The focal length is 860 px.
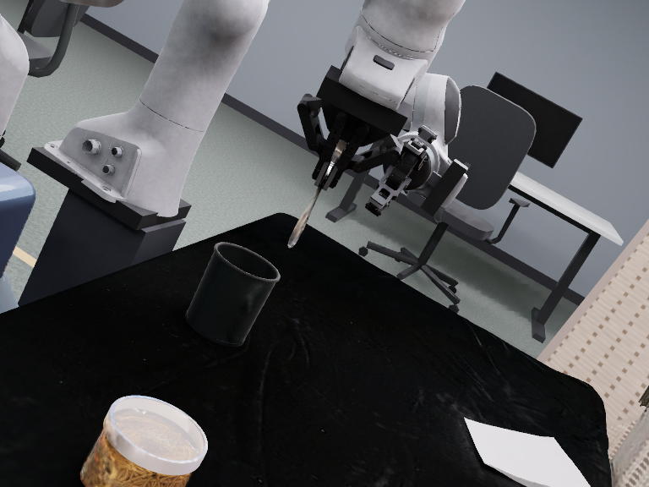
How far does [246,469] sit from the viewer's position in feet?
2.682

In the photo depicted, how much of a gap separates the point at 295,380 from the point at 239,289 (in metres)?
0.136

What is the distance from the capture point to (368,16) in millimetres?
837

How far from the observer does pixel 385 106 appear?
2.737ft

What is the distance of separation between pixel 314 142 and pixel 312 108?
3.9 centimetres

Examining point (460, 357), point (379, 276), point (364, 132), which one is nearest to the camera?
point (364, 132)

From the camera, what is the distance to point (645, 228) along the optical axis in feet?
6.637

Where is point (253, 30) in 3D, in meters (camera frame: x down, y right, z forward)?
(-0.296, -0.098, 1.192)

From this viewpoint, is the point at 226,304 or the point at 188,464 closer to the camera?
the point at 188,464

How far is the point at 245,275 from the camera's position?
100.4 centimetres

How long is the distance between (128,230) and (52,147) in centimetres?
18.9

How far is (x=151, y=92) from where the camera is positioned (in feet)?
4.110

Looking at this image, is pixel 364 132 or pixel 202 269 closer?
pixel 364 132

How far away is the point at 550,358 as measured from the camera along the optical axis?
6.987ft

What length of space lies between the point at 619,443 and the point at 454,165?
0.982m

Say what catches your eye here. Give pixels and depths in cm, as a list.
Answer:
- round container (162, 433): 68.7 cm
- white napkin (497, 444): 116.2 cm

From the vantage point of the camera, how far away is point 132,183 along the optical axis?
4.124 feet

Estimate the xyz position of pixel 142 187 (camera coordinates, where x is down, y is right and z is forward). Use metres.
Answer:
(-0.083, -0.268, 1.266)
